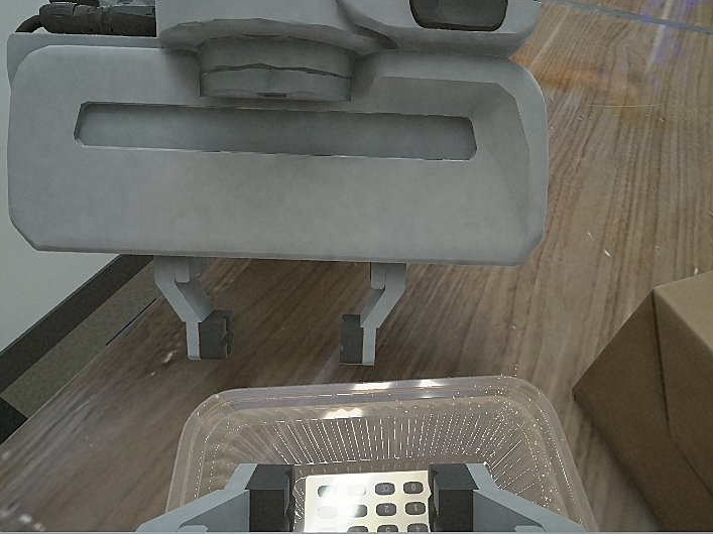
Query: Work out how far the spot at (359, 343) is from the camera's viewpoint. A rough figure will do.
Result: It's roughly 19 cm from the lens.
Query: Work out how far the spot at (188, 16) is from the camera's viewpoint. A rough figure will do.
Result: It's roughly 14 cm from the lens.
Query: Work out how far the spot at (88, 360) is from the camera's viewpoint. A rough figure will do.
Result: It's roughly 121 cm from the lens.
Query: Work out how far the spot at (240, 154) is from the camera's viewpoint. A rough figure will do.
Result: It's roughly 16 cm from the lens.
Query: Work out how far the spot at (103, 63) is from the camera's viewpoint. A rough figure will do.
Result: It's roughly 16 cm from the lens.
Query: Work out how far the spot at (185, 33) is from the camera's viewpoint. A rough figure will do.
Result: It's roughly 14 cm from the lens.
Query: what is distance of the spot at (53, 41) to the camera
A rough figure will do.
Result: About 17 cm from the camera.
